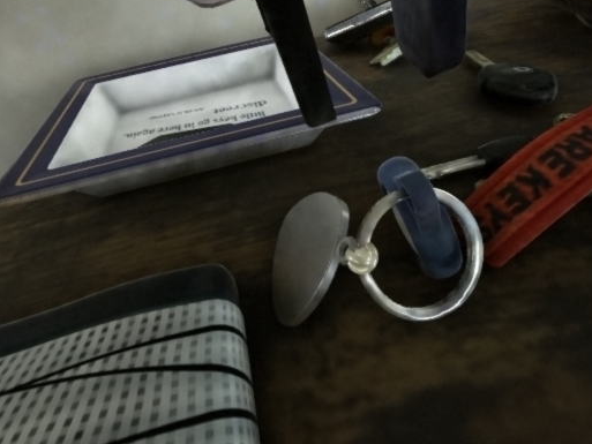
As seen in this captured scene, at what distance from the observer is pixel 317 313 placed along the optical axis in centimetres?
8.9

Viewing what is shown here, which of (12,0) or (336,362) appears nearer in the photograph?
(336,362)

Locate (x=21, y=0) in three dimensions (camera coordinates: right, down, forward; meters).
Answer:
(-0.222, -0.179, 0.216)

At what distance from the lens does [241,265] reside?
10.4cm

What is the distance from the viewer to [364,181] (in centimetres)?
13.0

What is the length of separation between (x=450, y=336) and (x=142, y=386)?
0.08 m

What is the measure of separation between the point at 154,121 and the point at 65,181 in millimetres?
93

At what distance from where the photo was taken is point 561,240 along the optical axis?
0.10 metres

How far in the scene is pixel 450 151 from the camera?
0.14 m

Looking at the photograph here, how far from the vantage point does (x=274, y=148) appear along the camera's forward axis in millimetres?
146

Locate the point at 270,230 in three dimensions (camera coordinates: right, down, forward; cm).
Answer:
(-1.1, 0.3, 11.5)

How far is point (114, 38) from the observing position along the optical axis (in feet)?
0.82

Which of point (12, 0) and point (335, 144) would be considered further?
point (12, 0)

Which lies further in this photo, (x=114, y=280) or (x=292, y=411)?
(x=114, y=280)

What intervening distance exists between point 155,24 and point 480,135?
0.28 meters

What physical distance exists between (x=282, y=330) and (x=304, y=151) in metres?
0.10

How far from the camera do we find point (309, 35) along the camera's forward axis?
0.05m

